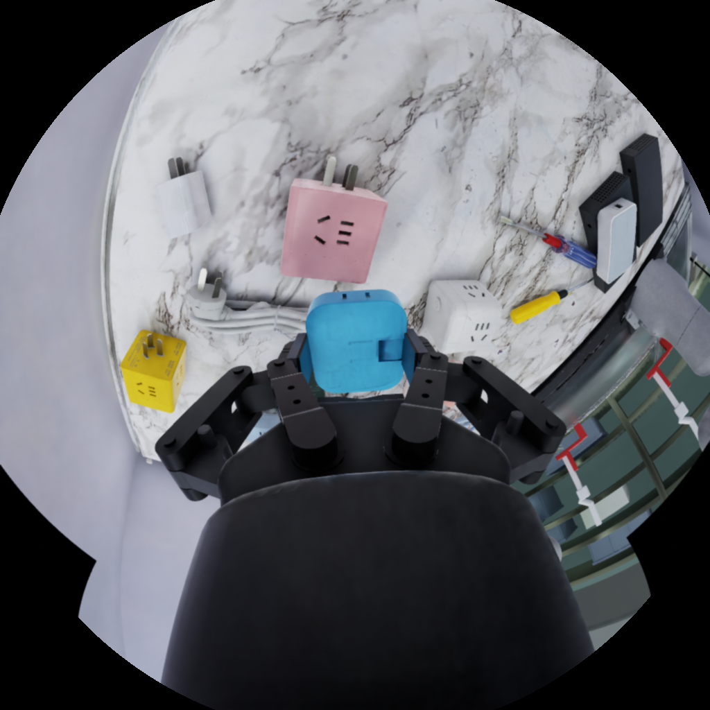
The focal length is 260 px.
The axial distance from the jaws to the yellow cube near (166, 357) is 0.057 m.
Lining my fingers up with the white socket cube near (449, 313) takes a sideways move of 0.083 m right.
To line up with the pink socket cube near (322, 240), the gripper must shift left.
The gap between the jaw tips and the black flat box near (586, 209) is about 0.315 m.
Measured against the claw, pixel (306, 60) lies left.
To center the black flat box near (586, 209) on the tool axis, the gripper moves 0.270 m right and 0.135 m up.
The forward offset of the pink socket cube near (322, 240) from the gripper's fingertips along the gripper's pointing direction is 0.025 m.
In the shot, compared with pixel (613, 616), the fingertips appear higher.
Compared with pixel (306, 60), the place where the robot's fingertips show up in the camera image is lower.
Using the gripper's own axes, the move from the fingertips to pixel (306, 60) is 0.034 m left, 0.208 m up and 0.036 m forward.
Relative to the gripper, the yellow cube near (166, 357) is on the left.
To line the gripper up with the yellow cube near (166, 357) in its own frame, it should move 0.190 m left and 0.033 m down.
